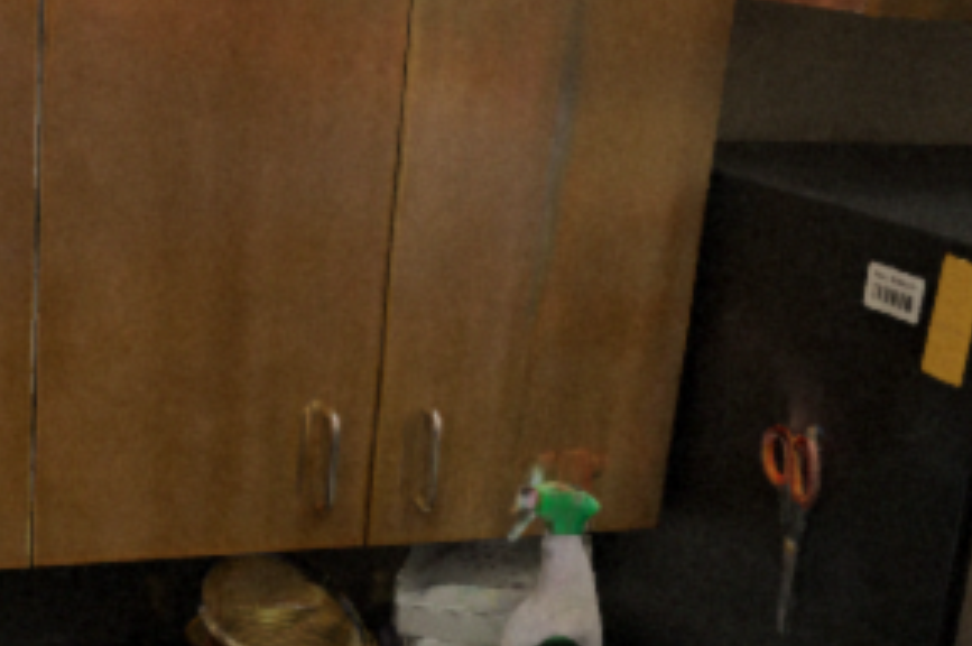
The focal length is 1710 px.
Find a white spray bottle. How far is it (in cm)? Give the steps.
Location: (566, 603)
Edge pixels: (514, 609), (598, 618)
Size in the image = sqrt((598 - 514)^2 + (618 - 609)^2) = 84 px
Actual size: about 8.4 cm
Distance = focal length * actual size / size in the image = 1710 * 8.4 / 84 = 171.0 cm
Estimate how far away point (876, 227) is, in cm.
150.9
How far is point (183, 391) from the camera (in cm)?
161.8
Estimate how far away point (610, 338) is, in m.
1.750
